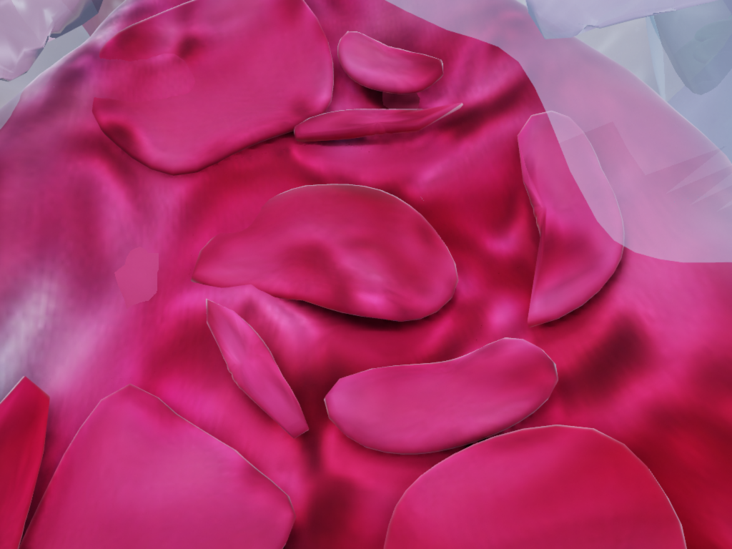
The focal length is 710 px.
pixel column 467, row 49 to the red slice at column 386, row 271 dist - 9.4 centimeters
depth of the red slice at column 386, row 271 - 16.5 centimeters
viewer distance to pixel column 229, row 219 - 18.2 centimeters
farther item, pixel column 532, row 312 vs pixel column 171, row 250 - pixel column 171, row 250
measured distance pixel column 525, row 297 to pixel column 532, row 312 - 1.3 centimeters
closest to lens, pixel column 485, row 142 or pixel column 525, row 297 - pixel column 525, row 297
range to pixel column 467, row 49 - 22.2 centimeters
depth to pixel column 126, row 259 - 18.0 centimeters
